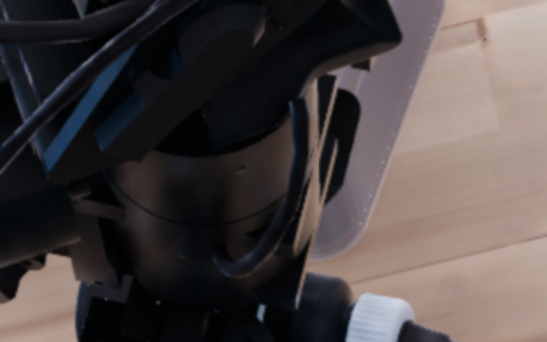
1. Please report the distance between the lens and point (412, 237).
1128 mm
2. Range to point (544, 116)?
1140 mm
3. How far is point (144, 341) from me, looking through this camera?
942 mm
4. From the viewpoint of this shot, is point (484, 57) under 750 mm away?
no
